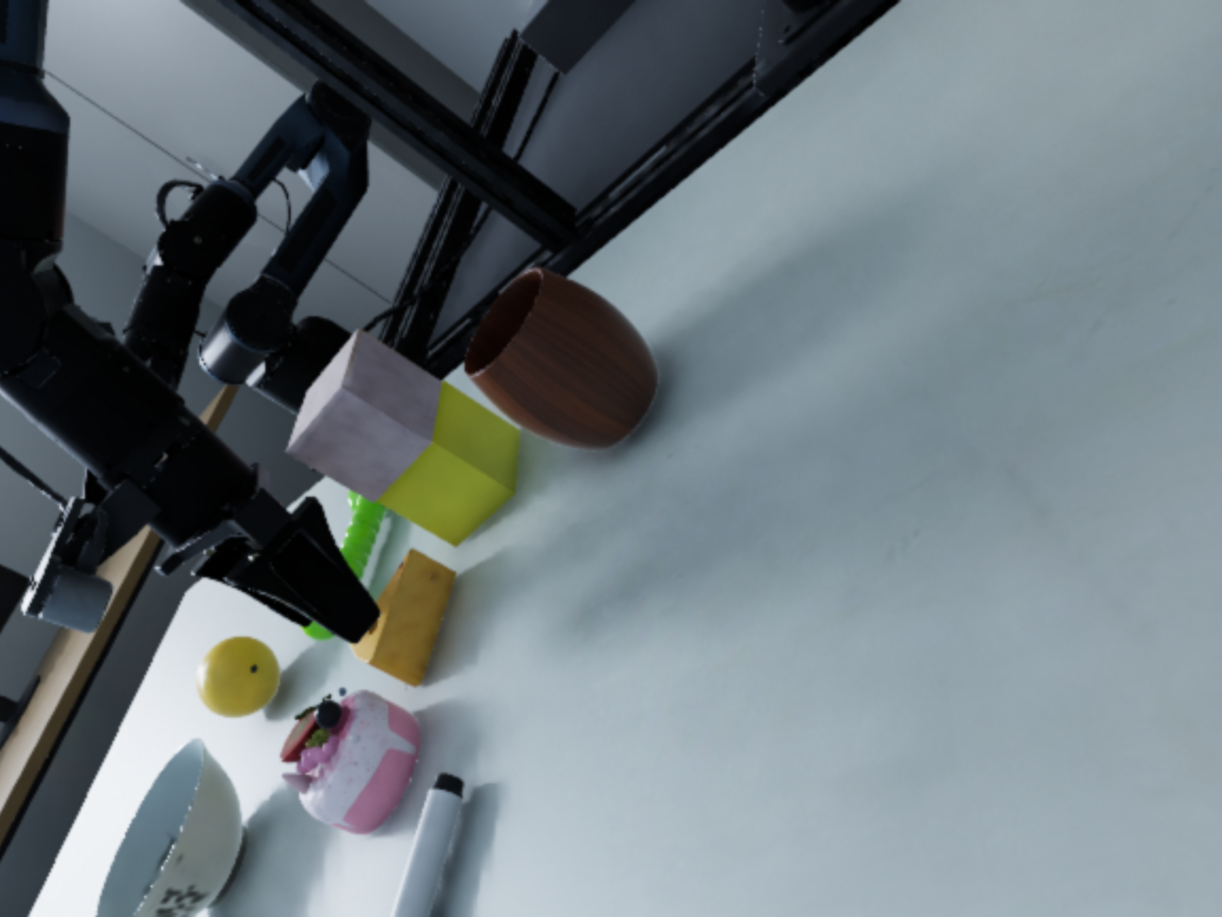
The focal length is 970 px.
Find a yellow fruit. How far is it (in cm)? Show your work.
Position in the image: (247, 667)
Opposite edges: (197, 677), (280, 677)
Apparent size = 280 - 197 = 83 px
Real size ≈ 5.8 cm
Distance from the camera = focal length × real size / apparent size = 970 × 5.8 / 83 = 67.8 cm
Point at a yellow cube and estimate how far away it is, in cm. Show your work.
Position in the image: (476, 448)
Opposite edges: (425, 530), (492, 412)
Apparent size = √((492 - 425)² + (530 - 412)²) = 136 px
Real size ≈ 8.3 cm
Distance from the camera = focal length × real size / apparent size = 970 × 8.3 / 136 = 59.2 cm
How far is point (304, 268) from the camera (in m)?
0.974
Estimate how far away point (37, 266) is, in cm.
44.9
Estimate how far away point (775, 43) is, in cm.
55.8
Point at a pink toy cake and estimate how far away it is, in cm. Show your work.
Position in the image: (376, 737)
Opposite edges: (317, 819), (379, 695)
Apparent size = √((379 - 317)² + (819 - 695)²) = 139 px
Real size ≈ 6.6 cm
Distance from the camera = focal length × real size / apparent size = 970 × 6.6 / 139 = 46.1 cm
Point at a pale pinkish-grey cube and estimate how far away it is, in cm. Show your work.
Position in the image: (389, 393)
Opposite edges: (330, 477), (407, 359)
Apparent size = √((407 - 330)² + (477 - 359)²) = 141 px
Real size ≈ 8.2 cm
Distance from the camera = focal length × real size / apparent size = 970 × 8.2 / 141 = 56.4 cm
